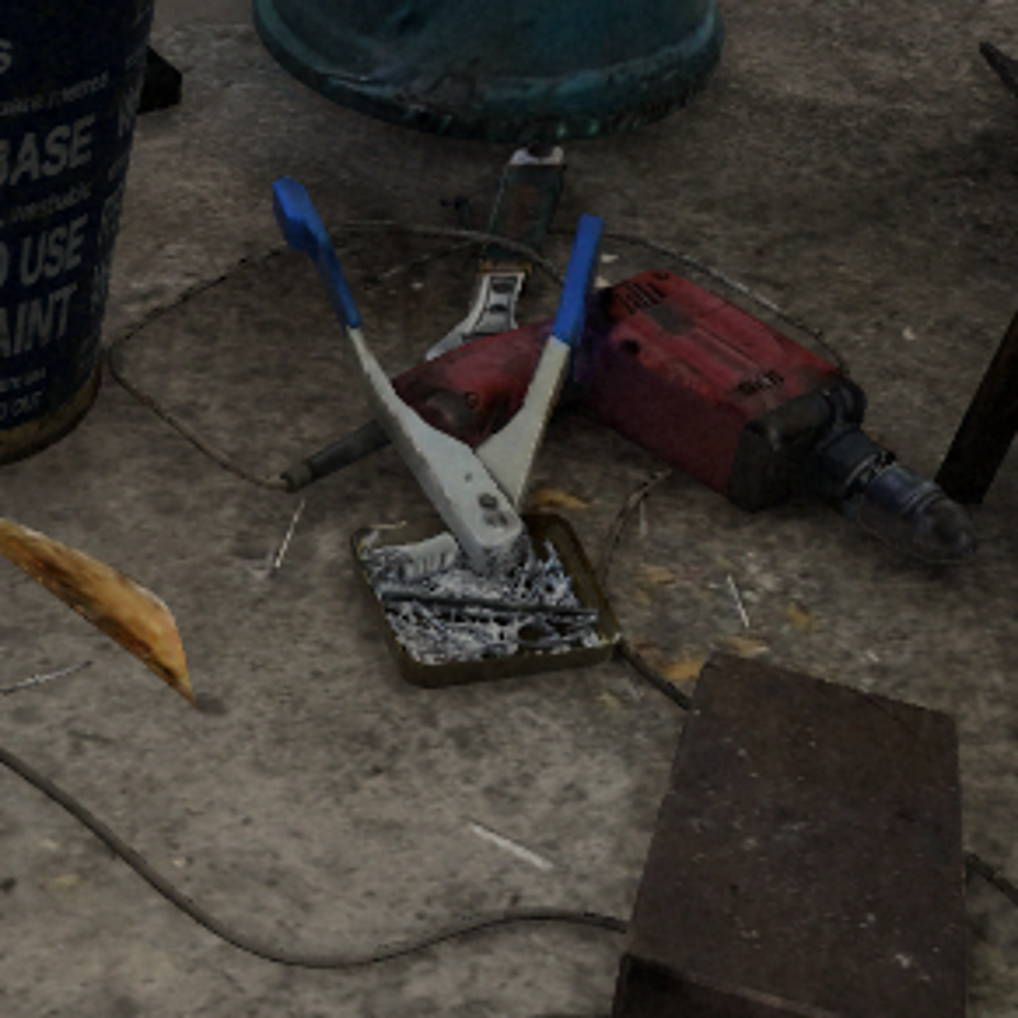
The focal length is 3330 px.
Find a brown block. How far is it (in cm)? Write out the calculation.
Position in the image: (827, 795)
Opposite edges: (647, 857), (965, 941)
Size in the image = sqrt((965 - 647)**2 + (941 - 857)**2) = 329 px
Real size ~ 12.6 cm
Depth = focal length * real size / size in the image = 3330 * 12.6 / 329 = 127.5 cm
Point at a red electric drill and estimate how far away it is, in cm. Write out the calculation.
Position in the image: (666, 358)
Opposite edges: (745, 512), (815, 353)
Size in the image = sqrt((815 - 745)**2 + (512 - 353)**2) = 174 px
Real size ~ 8.6 cm
Depth = focal length * real size / size in the image = 3330 * 8.6 / 174 = 164.6 cm
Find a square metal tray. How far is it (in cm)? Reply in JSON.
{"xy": [463, 676], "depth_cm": 148.4}
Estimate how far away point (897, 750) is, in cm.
139.7
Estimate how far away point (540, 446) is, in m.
1.577
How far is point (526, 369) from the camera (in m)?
1.612
